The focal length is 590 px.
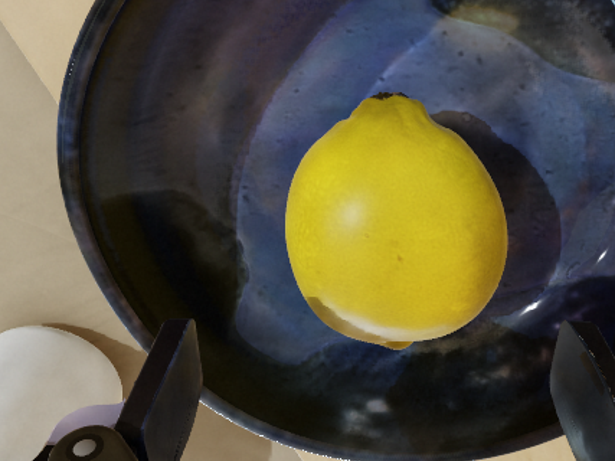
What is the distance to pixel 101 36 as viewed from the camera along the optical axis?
146 mm

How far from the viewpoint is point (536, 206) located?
0.679ft

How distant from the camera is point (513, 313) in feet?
0.719

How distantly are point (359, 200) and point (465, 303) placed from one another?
0.043 meters

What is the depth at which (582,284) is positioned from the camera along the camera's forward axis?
20.6cm

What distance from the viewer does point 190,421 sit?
0.135 meters

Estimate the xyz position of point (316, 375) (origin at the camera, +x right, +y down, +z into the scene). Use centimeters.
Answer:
(0.3, 5.4, 22.1)

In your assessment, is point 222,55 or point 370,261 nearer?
point 370,261

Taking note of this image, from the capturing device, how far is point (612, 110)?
7.17 inches

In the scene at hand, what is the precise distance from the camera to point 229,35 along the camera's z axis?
0.599ft

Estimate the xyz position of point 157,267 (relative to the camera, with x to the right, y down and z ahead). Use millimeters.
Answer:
(-48, 12, 195)

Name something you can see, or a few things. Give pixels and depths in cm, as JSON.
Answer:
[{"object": "yellow lemon", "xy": [408, 192], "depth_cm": 15.2}]

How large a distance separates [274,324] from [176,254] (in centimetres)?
4.7

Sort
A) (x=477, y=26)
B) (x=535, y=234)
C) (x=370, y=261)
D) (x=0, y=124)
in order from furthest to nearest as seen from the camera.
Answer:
(x=0, y=124)
(x=535, y=234)
(x=477, y=26)
(x=370, y=261)

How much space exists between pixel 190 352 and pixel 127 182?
0.217 ft

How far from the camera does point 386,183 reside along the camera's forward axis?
15.3cm

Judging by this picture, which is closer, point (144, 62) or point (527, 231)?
point (144, 62)

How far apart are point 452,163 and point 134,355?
9.60 inches
